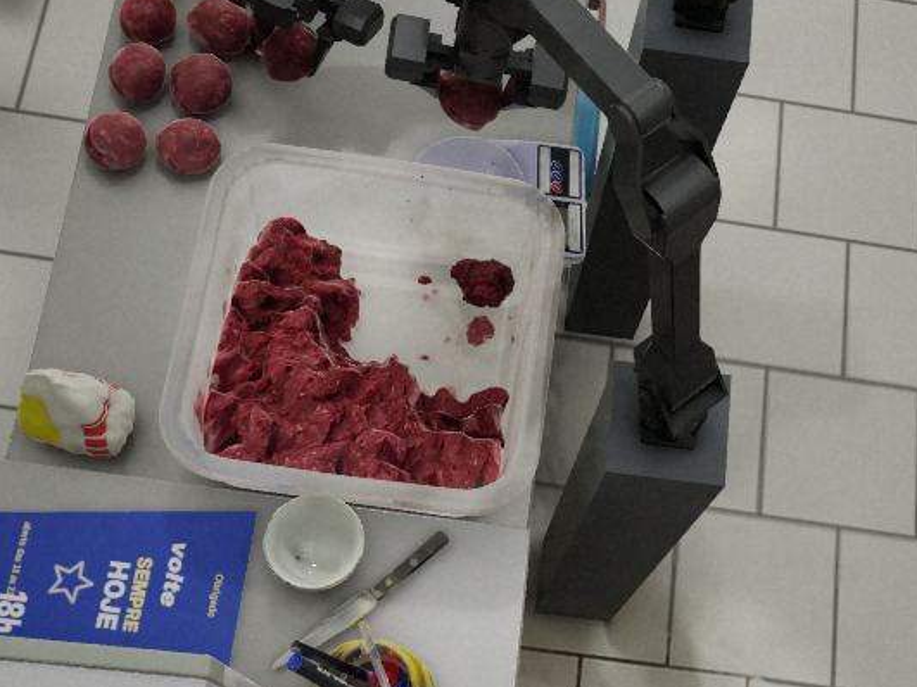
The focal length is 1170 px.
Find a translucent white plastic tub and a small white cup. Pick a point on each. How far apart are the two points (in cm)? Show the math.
Translucent white plastic tub: pixel (392, 247), depth ≈ 138.9 cm
Small white cup: pixel (292, 537), depth ≈ 124.4 cm
Offset across the image ≈ 35.1 cm
Depth offset = 138.9 − 124.4 = 14.5 cm
Distance = √(offset across the image² + depth offset²) = √(35.1² + 14.5²) = 38.0 cm
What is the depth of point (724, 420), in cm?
138.3
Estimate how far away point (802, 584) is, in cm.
224.9
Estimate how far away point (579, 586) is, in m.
1.934
